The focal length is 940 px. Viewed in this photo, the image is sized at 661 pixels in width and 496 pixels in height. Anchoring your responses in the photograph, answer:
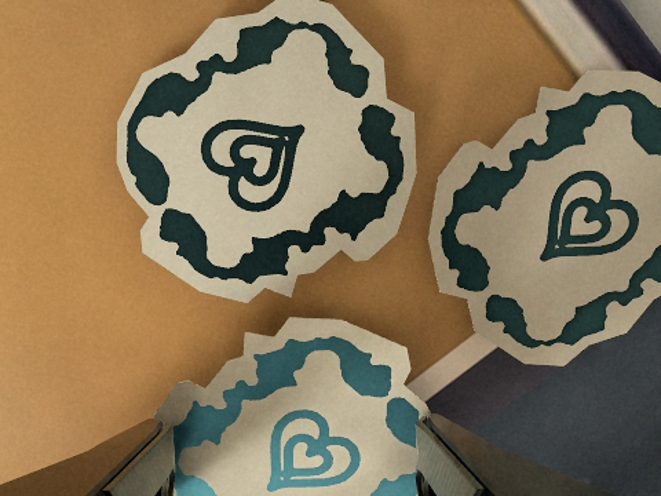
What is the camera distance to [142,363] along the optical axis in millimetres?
197

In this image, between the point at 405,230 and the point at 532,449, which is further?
the point at 532,449

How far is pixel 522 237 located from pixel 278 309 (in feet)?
0.168

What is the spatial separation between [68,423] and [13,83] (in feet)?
0.241

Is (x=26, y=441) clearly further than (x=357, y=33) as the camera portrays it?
Yes

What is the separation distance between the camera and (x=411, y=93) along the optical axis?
180mm

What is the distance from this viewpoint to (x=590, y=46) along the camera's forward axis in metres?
0.178

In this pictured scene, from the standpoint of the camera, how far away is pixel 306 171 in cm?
18.2

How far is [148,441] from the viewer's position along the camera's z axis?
0.166 m

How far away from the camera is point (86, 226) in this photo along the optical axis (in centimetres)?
18.7

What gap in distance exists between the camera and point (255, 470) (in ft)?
0.622

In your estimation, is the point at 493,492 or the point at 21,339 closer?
the point at 493,492

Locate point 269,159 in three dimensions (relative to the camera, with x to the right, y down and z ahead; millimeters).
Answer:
(-12, -17, 181)

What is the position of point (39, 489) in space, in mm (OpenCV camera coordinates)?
(-41, 34, 131)

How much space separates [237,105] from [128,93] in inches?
0.83

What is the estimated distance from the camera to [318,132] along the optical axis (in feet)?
0.590

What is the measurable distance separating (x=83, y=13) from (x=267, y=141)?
42 mm

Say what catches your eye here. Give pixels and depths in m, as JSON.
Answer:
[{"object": "emblem tag", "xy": [249, 150], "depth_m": 0.180}]
